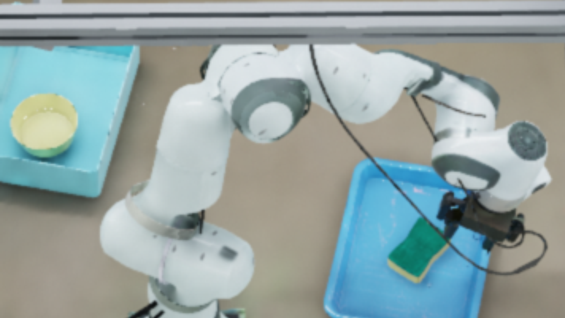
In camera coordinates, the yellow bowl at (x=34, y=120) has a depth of 4.62 m.
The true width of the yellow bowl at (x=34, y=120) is 0.11 m.
